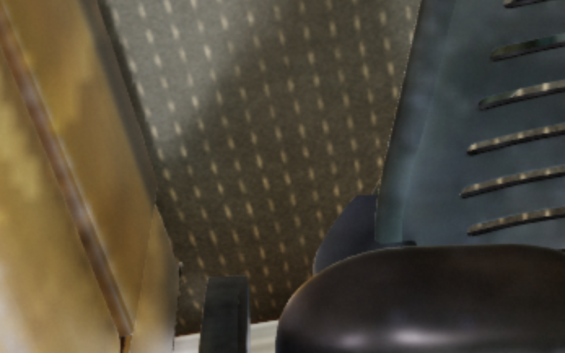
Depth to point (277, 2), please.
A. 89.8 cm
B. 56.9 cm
A.
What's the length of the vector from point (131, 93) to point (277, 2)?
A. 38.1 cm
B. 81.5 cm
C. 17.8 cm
C.
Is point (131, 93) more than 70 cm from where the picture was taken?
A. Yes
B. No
A.
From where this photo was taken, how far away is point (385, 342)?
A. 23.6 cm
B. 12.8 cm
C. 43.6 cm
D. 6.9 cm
B.
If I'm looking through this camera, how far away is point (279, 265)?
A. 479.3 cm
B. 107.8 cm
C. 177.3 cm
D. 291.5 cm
B.
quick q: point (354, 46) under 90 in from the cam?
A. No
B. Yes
B.
